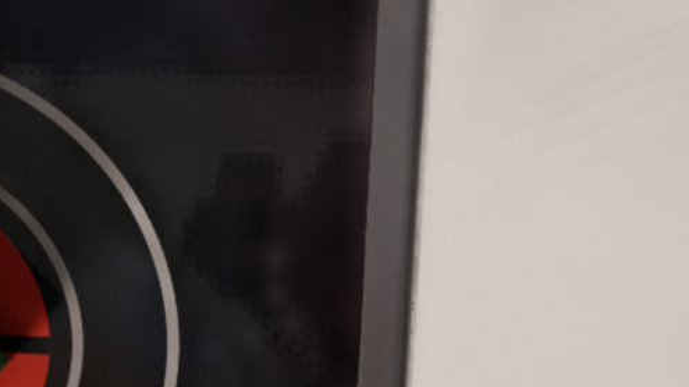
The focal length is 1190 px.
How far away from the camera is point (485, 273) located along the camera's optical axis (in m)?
0.19

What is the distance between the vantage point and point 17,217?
185mm

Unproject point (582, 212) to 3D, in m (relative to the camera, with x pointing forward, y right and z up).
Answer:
(0.188, 0.038, -0.003)

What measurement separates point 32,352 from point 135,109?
4.2 centimetres

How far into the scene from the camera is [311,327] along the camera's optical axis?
0.19 meters

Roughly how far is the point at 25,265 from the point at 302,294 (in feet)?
0.14

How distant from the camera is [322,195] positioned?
18.4cm

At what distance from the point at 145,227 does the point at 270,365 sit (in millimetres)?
29

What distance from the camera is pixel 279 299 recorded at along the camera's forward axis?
0.613ft

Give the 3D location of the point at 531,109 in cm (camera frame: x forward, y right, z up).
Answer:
(18.6, 2.9, 1.3)

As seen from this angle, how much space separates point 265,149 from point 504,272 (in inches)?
1.69

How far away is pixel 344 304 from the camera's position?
18.7 cm

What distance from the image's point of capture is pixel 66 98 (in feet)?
0.60

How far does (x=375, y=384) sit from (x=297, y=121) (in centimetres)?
4.4

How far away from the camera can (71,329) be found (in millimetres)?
188

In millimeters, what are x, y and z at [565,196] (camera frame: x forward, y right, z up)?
(188, 35, -1)

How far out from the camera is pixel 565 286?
19.0 cm

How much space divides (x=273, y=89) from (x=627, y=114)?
55mm
